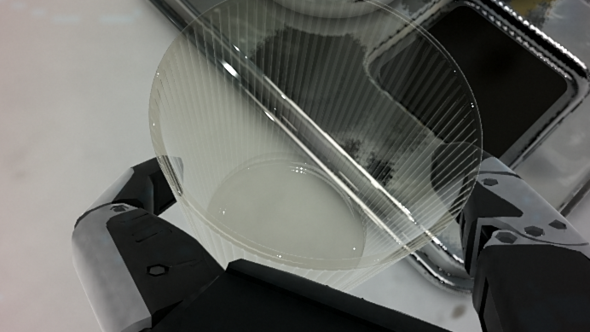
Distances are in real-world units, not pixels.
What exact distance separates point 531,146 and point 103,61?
261 mm

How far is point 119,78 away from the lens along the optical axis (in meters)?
0.294

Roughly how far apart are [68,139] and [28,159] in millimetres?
23

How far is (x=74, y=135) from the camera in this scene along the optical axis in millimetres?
277

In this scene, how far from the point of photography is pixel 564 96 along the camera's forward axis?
28.7cm

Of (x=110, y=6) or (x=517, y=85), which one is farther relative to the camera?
(x=110, y=6)

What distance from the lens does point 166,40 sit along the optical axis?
0.307 meters

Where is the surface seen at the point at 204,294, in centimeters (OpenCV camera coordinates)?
(-1.5, 2.1, 7.7)

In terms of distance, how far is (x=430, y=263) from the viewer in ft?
0.810

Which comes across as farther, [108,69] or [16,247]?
[108,69]

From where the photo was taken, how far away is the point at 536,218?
114mm

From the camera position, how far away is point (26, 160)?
0.883 feet

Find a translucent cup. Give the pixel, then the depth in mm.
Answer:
(300, 178), 218 mm

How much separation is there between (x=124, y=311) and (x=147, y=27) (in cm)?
26.6

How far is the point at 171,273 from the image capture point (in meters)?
0.088

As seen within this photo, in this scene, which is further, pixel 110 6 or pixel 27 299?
pixel 110 6

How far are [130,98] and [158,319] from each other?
0.765 ft

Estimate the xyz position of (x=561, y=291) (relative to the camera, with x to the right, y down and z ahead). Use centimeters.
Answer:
(5.2, 2.4, 9.1)
